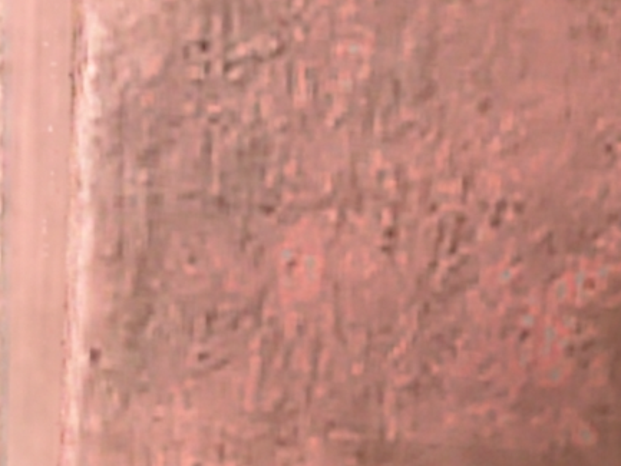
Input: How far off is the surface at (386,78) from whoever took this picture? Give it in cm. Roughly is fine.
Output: 15 centimeters
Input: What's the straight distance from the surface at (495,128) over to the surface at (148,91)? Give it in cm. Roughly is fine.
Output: 6 centimeters
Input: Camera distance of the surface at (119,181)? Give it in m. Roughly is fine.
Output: 0.15 meters
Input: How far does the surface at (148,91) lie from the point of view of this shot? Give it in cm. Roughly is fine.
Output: 15 centimeters
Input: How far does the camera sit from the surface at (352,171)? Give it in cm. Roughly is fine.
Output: 15 centimeters
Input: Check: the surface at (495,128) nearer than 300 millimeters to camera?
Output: yes
